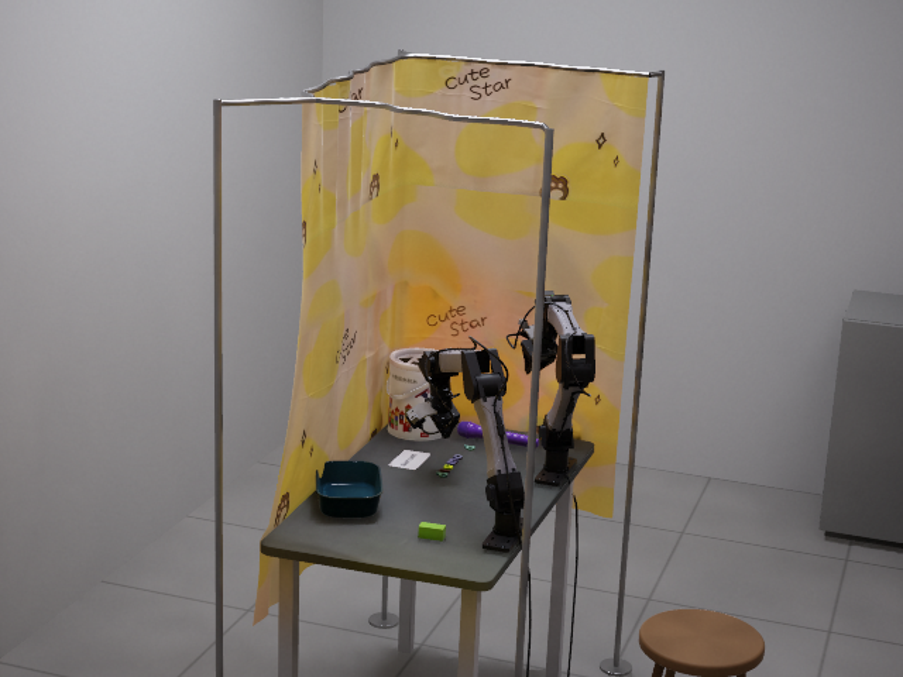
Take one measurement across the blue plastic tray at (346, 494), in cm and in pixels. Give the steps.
Actual size ~ 17.4 cm
Edges: (316, 489), (382, 489)
Apparent size = 382 - 316 = 66 px
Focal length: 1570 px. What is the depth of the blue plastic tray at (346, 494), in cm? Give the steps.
Distance = focal length * actual size / apparent size = 1570 * 17.4 / 66 = 413.9 cm
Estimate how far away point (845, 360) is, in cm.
556.1
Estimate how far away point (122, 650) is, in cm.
477.1
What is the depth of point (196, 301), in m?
5.623
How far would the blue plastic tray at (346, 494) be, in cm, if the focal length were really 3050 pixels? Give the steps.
Distance = focal length * actual size / apparent size = 3050 * 17.4 / 66 = 804.1 cm
